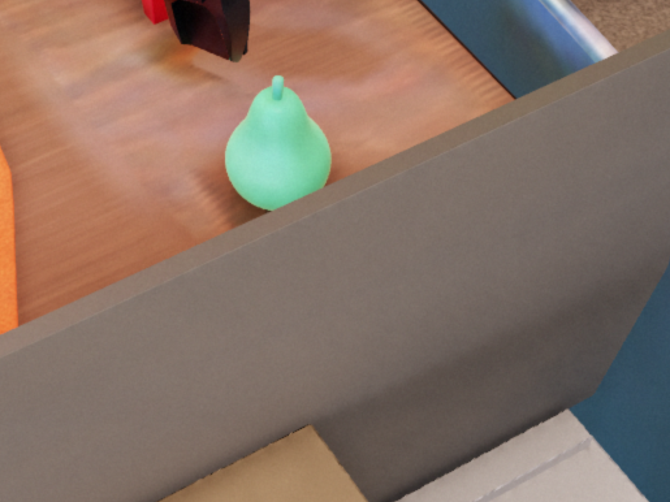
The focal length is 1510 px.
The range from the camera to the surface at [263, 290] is 40 centimeters.
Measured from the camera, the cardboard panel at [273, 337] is 43 centimeters away.
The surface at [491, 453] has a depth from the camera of 65 centimeters.
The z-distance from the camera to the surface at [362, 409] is 52 centimeters.
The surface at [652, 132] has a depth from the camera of 47 centimeters.
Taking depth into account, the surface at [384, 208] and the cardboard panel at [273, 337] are 5 centimeters apart.
